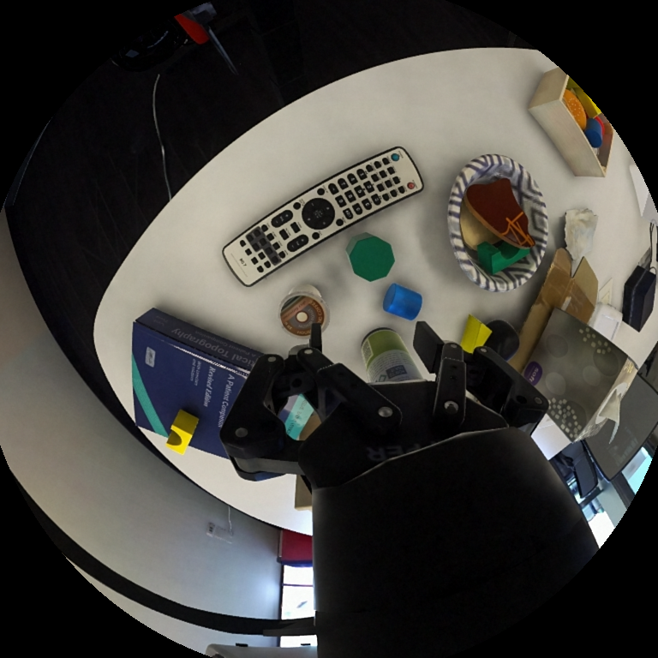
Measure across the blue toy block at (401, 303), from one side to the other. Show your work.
Actual span ≈ 3.0 cm
Opposite edges: (397, 316), (407, 288)
Span in pixels = √((407 − 397)² + (316 − 288)²) = 30 px
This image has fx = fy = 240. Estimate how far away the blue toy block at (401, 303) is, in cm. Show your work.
Depth = focal length × actual span / span in pixels = 240 × 3.0 / 30 = 24.0 cm
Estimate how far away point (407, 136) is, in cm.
18.1
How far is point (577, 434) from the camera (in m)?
0.141
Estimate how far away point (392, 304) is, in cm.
23.1
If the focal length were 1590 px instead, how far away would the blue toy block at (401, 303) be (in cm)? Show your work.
Depth = focal length × actual span / span in pixels = 1590 × 3.0 / 30 = 159.0 cm
